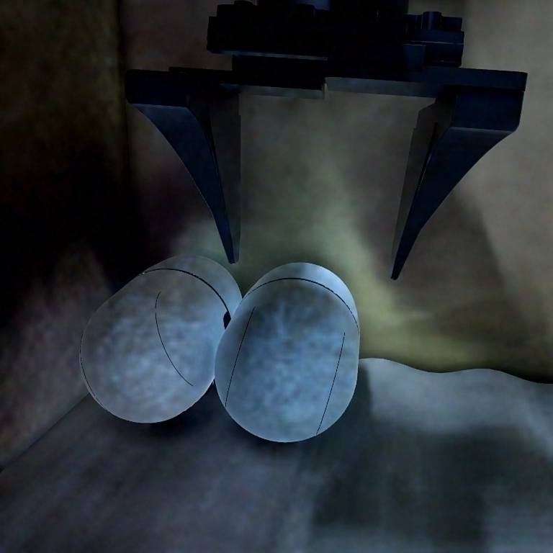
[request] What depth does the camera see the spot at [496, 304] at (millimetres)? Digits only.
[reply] 371
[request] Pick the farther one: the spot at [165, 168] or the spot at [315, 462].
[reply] spot at [165, 168]
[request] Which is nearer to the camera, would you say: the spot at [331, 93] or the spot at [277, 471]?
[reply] spot at [277, 471]
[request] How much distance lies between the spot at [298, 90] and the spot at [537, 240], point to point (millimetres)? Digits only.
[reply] 186
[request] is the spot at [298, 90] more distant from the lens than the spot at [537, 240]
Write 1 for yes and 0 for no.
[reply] 0
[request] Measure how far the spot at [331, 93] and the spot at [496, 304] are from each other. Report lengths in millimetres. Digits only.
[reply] 157
